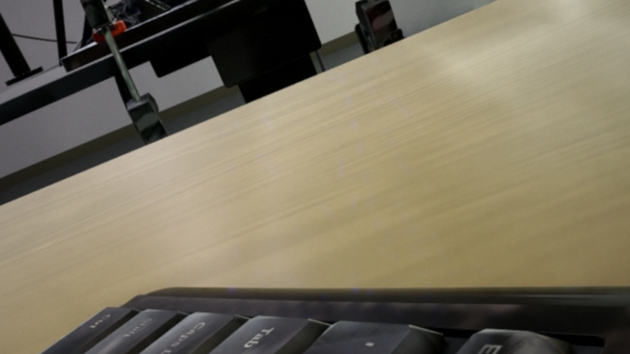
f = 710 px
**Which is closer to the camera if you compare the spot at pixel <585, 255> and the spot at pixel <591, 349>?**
The spot at pixel <591, 349>

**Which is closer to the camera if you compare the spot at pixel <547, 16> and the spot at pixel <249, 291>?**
The spot at pixel <249, 291>

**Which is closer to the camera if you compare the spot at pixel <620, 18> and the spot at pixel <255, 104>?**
The spot at pixel <620, 18>

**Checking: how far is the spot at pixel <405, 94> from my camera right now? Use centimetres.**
Around 29.7 cm

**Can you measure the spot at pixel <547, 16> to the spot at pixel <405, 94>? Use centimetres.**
Around 8.4 cm

